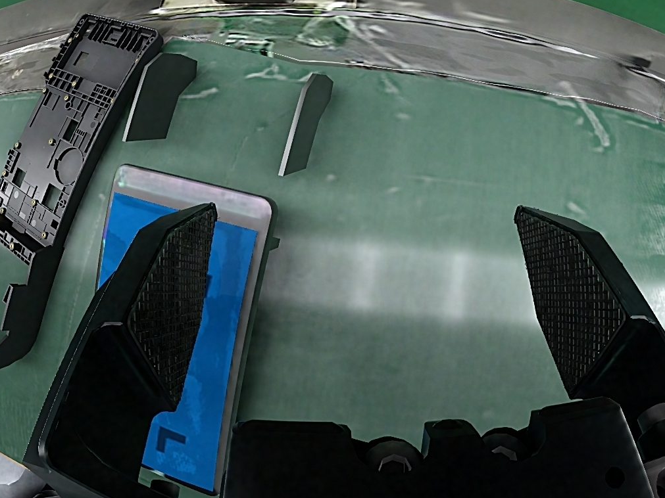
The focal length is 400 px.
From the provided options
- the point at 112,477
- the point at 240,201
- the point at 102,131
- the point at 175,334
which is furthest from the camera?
the point at 102,131

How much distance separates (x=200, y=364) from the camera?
157 mm

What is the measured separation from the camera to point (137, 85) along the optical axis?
7.68 inches

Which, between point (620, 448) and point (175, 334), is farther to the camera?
point (175, 334)

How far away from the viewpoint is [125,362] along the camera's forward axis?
63mm

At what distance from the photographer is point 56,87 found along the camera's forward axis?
19.7 cm

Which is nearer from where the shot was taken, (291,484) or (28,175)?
(291,484)

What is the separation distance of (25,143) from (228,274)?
0.581 feet

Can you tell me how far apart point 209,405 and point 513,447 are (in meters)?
0.156

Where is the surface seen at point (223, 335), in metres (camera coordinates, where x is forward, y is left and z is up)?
(0.155, 0.044, -0.035)

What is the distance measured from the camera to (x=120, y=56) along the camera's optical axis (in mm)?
197

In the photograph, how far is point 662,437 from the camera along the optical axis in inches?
1.51

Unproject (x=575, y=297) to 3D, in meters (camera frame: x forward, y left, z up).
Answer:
(0.074, -0.052, -0.011)

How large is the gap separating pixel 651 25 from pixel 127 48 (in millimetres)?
346

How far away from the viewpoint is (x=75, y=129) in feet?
0.630

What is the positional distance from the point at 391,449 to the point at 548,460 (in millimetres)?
13

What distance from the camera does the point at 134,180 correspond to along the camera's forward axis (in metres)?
0.155

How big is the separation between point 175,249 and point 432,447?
6.7 cm

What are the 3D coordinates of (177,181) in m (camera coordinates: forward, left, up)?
(0.153, 0.063, 0.027)

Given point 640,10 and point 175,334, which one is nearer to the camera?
point 175,334

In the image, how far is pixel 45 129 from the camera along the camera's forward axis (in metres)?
0.195

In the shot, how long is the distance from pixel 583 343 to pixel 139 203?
0.162 metres

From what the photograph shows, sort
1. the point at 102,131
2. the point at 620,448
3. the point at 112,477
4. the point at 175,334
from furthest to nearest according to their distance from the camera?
1. the point at 102,131
2. the point at 175,334
3. the point at 112,477
4. the point at 620,448
